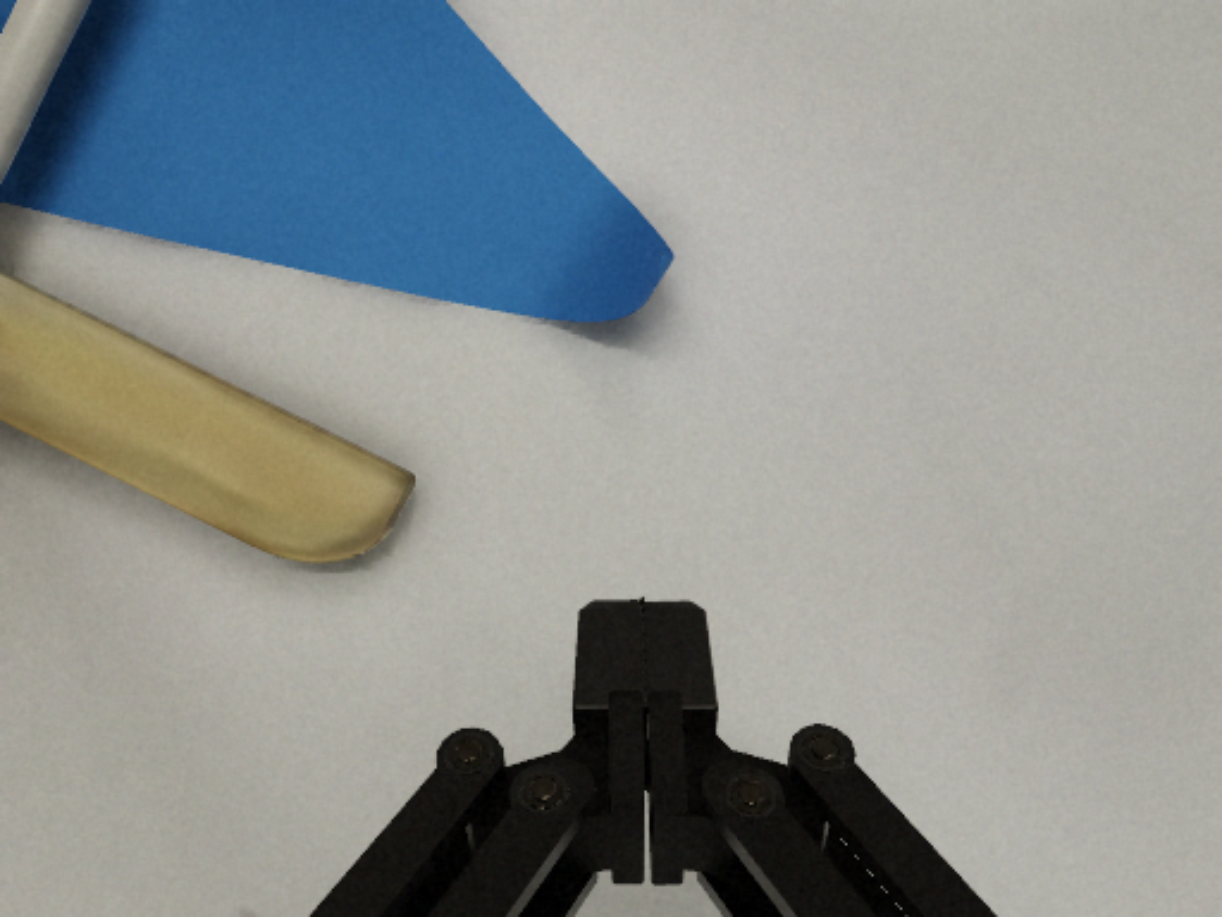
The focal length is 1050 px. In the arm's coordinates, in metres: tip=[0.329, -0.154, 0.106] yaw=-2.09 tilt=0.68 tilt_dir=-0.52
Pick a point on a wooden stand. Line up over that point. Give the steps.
Wooden stand: pixel (201, 471)
Going straight down, the gripper lands at: (630, 539)
Offset right in the image ~ -0.097 m
Offset up in the image ~ 0.016 m
Image right, in the arm's axes = (cos(yaw), sin(yaw)) = (cos(-2.09), sin(-2.09)) = (-0.496, -0.868)
Image up, in the arm's axes = (-sin(yaw), cos(yaw)) = (0.868, -0.496)
Move = offset right * image right + offset up * image up = -0.097 * (-0.496, -0.868) + 0.016 * (0.868, -0.496) = (0.062, 0.076) m
Goal = tip + move = (0.329, -0.154) + (0.062, 0.076) = (0.391, -0.078) m
Length of the move = sqrt(0.062**2 + 0.076**2) = 0.098 m
Lined up already (within 0.02 m)? 0.098 >= 0.02, so no
